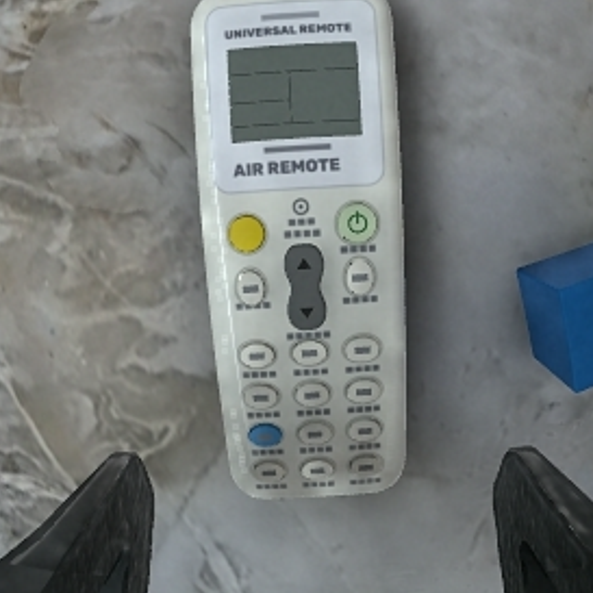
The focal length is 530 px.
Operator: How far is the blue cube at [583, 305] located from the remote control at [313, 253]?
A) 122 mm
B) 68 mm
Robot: B
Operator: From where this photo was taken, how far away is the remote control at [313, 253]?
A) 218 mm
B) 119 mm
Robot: B
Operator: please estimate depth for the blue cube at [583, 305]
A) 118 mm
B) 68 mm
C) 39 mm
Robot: A
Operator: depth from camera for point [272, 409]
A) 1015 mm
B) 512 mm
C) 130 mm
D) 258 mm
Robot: C
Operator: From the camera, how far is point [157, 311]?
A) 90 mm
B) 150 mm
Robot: B
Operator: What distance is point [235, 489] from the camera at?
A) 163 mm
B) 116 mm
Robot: A
